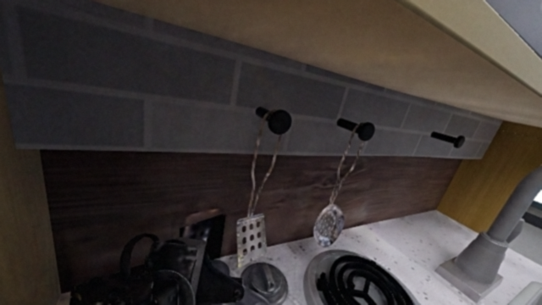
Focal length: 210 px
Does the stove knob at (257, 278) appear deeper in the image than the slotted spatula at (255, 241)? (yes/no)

Yes

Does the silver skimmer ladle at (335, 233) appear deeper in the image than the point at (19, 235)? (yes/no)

Yes

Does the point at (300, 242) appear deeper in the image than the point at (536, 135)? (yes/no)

No

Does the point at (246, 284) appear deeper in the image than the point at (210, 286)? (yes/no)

Yes

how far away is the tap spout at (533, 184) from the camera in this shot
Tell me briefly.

Roughly 10.1 inches.

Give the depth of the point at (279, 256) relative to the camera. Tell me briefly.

The depth is 11.0 inches.

